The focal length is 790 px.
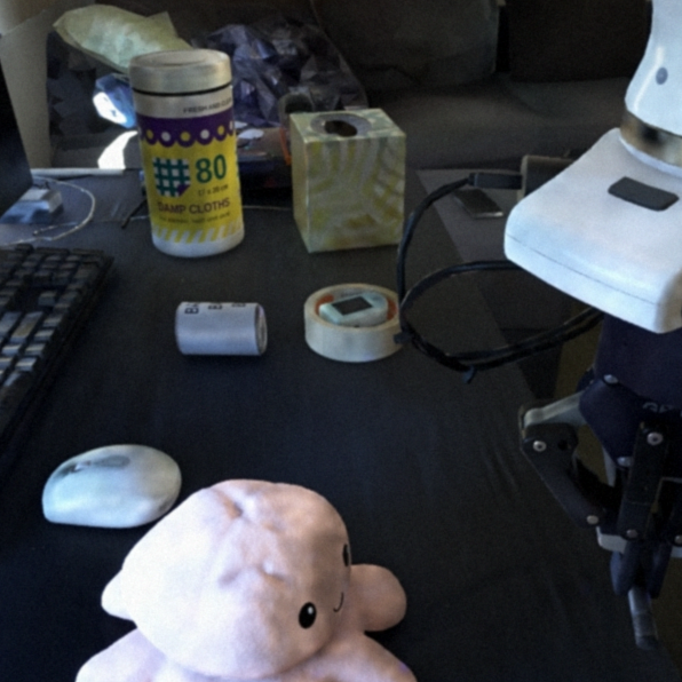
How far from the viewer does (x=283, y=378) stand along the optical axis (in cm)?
68.0

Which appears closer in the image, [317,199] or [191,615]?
[191,615]

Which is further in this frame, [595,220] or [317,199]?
[317,199]

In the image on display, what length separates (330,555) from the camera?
404mm

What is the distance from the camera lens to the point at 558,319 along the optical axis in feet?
5.27

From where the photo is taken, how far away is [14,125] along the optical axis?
82.5 centimetres

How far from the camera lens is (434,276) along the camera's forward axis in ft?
1.11

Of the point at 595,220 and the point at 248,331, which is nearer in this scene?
the point at 595,220

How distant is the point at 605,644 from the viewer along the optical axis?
445 mm

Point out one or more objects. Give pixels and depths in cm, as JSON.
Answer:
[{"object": "bandage roll", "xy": [215, 338], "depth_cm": 68.8}, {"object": "wipes canister", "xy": [175, 175], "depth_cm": 84.1}, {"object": "patterned tissue box", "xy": [349, 145], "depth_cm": 84.2}, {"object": "white computer mouse", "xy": [118, 491], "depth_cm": 51.7}, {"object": "phone", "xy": [476, 200], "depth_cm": 180.3}]

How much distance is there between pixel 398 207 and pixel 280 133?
0.898 ft

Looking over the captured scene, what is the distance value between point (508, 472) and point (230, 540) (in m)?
0.26

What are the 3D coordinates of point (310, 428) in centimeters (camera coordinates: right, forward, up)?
(-2.4, 61.8, -6.8)

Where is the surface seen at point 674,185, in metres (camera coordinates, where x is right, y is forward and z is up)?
(0.104, 0.248, 0.048)

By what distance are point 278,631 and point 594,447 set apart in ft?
4.88

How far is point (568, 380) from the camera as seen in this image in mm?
1969

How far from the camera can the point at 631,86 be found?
0.895 feet

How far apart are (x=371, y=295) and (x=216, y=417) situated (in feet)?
0.63
